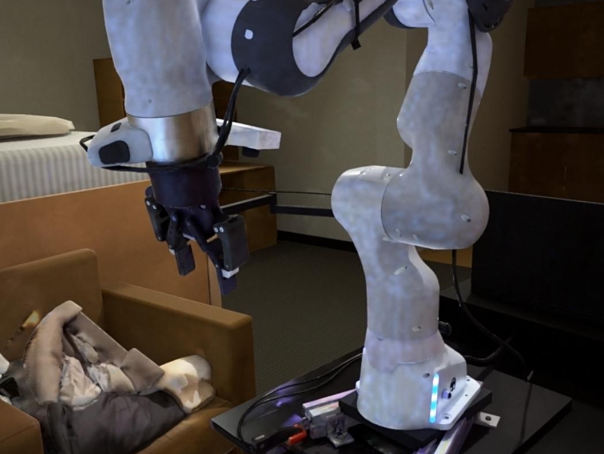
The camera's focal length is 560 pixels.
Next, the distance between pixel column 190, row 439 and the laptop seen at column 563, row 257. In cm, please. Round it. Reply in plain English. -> About 102 cm, straight-line.
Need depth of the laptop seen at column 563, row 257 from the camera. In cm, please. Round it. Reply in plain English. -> Estimated at 118 cm.
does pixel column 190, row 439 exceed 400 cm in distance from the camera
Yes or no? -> No
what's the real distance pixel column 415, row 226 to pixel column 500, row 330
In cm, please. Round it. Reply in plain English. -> About 61 cm apart.
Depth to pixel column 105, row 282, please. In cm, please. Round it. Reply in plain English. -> 204 cm, roughly.
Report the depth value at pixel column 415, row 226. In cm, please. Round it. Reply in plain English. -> 77 cm or so.
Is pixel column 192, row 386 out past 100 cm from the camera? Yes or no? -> Yes
